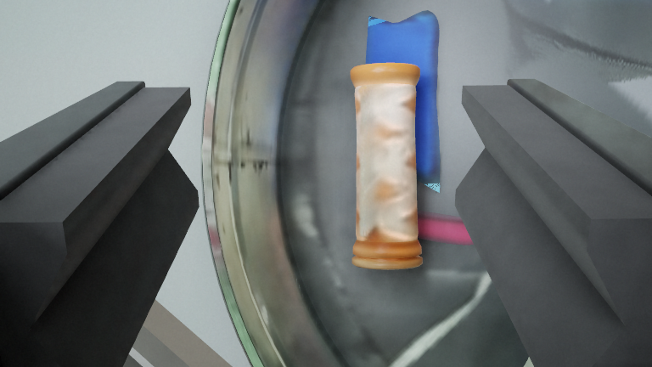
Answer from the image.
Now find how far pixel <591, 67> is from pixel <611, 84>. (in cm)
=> Approximately 0.7 cm.
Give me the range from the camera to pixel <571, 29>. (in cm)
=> 18.3 cm or so.
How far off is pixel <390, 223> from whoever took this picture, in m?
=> 0.177 m or so.
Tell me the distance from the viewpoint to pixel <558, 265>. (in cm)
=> The camera is 7.3 cm from pixel <558, 265>.
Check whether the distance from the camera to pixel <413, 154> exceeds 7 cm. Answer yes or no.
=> Yes.
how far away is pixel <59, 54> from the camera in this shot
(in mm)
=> 229 mm, roughly.
